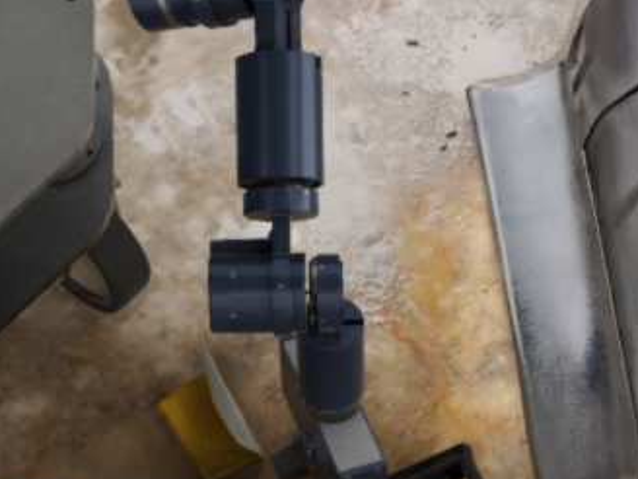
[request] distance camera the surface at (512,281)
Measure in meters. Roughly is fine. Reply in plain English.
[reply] The picture puts the surface at (512,281) at a depth of 3.0 meters.
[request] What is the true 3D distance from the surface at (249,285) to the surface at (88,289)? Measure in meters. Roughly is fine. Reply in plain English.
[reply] A straight line from the surface at (249,285) to the surface at (88,289) would be 0.5 meters long.
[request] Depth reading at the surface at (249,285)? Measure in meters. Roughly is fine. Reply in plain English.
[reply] The estimated depth of the surface at (249,285) from the camera is 2.5 meters.
